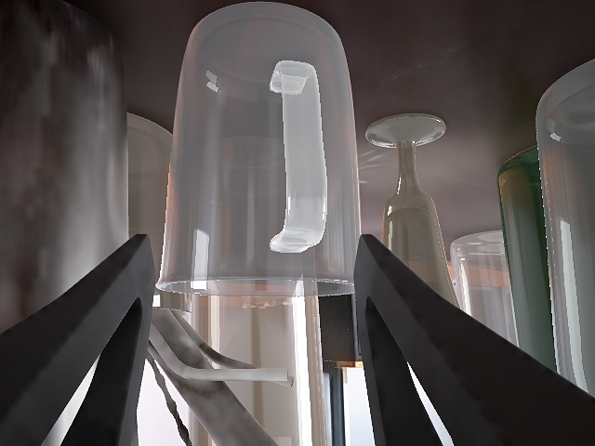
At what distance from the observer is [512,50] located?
0.638 ft

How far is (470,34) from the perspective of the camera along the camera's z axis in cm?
18.4

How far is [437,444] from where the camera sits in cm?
9.8

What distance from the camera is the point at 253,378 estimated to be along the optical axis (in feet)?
0.679

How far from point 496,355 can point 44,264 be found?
0.374 feet

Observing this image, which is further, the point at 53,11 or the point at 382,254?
the point at 53,11

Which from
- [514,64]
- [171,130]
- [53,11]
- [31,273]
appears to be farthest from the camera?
[171,130]

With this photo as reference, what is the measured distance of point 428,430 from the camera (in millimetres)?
99

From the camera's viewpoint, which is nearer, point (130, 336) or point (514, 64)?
point (130, 336)

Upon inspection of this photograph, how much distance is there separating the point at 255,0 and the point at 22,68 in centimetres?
7.5

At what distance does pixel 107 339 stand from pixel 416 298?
0.054 meters

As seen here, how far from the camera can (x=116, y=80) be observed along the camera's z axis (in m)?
0.170

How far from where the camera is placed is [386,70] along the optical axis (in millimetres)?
208

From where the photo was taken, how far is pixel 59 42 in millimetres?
151

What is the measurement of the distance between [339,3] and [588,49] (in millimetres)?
103

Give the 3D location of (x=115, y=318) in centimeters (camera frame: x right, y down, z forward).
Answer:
(-3.3, 1.7, 8.9)

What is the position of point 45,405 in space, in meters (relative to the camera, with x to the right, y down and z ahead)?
(-0.033, 0.024, 0.063)
